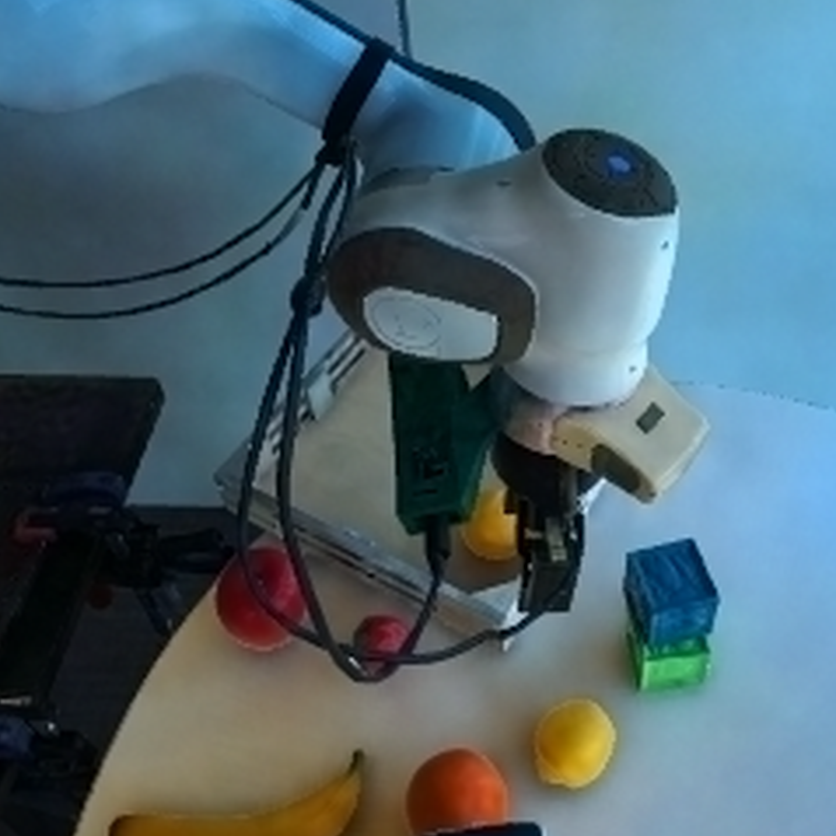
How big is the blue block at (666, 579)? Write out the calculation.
Real span ≈ 7.5 cm
Edge pixels: (657, 546), (684, 639)
Apparent span = √((684 - 657)² + (639 - 546)²) = 97 px
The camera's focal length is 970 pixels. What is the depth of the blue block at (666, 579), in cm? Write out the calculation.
Distance from the camera = focal length × real span / apparent span = 970 × 7.5 / 97 = 75.0 cm
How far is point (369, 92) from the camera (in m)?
0.54
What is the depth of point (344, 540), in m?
0.82
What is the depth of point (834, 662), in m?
0.79
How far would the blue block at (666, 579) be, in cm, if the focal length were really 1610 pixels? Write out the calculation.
Distance from the camera = focal length × real span / apparent span = 1610 × 7.5 / 97 = 124.5 cm
